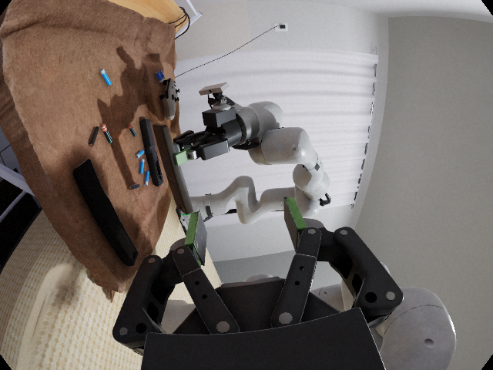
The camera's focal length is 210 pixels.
Shift the hand to face pixel (73, 48): how much over and up or down? Answer: Shift it 29.3 cm to the left and 20.6 cm up.
For the remote control at (167, 148), what's the left/right correction for the gripper? Answer: Around 12.2 cm to the left.
gripper to the black tv remote at (91, 186): go left or go right? Answer: left
So how far away from us is the remote control at (167, 148) in this picture? Answer: That's 34.5 cm.
Estimate depth: the black tv remote at (91, 186). Answer: Somewhere near 27.6 cm.
Where along the depth axis is pixel (172, 173), counting from the camera? Answer: 37.8 cm.
How much does the wrist need to advance for the fingertips to be even with pixel (68, 139)? Answer: Roughly 13.3 cm.
